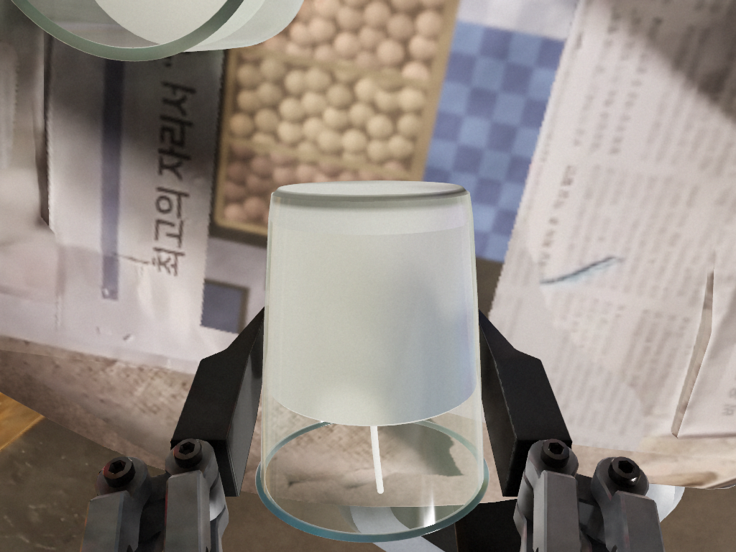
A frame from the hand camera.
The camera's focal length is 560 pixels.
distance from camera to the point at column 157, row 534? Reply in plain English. The z-distance from the camera to the point at column 157, row 534 is 0.119 metres.
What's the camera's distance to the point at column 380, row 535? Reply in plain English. The distance from the camera to the point at column 380, row 535 comes out to 0.136 metres.
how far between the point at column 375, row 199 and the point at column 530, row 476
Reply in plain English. A string stretched from the point at column 375, row 199 to the point at column 530, row 476 would measure 0.068 metres.
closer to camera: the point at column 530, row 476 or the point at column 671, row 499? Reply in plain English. Between the point at column 530, row 476 and the point at column 671, row 499, the one more in the foreground is the point at column 530, row 476.
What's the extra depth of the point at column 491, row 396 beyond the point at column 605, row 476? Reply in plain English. The point at column 491, row 396 sits deeper in the scene than the point at column 605, row 476, by 0.033 metres.
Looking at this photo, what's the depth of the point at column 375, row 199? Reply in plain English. From the viewpoint of this photo, the point at column 375, row 199 is 0.125 metres away.
